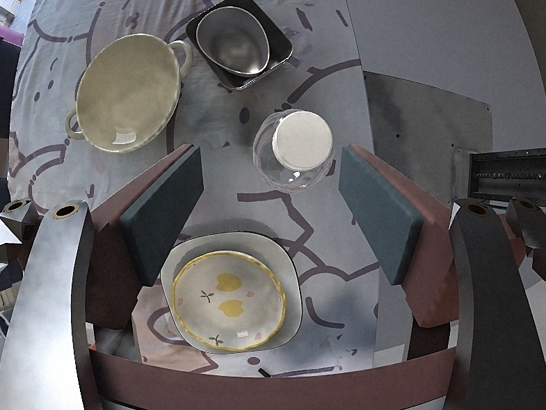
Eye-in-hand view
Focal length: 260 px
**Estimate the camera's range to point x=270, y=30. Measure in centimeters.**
About 29.6 centimeters.

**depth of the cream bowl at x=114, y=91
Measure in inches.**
Depth: 12.6 inches.

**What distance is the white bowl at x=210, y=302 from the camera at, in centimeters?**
I'd estimate 34.9 centimeters.

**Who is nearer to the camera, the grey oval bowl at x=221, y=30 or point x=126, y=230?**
Point x=126, y=230 is closer.

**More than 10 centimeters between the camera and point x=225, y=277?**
yes

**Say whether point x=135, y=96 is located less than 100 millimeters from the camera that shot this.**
no

